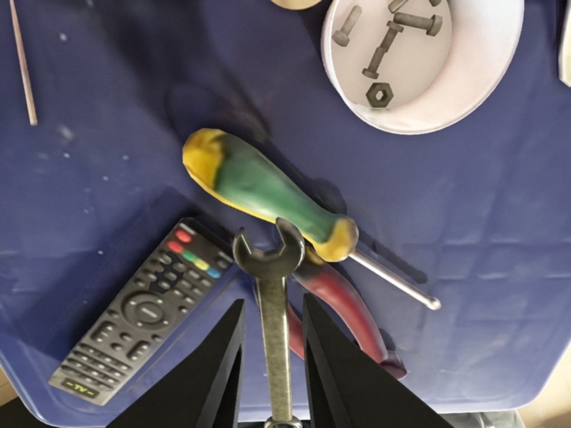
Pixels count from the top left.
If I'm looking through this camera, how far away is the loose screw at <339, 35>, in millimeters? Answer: 132mm.
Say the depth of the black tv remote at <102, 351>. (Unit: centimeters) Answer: 20.3cm.
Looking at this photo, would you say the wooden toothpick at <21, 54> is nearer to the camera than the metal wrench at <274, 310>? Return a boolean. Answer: False
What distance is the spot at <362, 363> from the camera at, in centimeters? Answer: 6.5cm.
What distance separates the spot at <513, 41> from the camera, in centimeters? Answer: 10.8cm.
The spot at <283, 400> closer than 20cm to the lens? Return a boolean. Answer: True
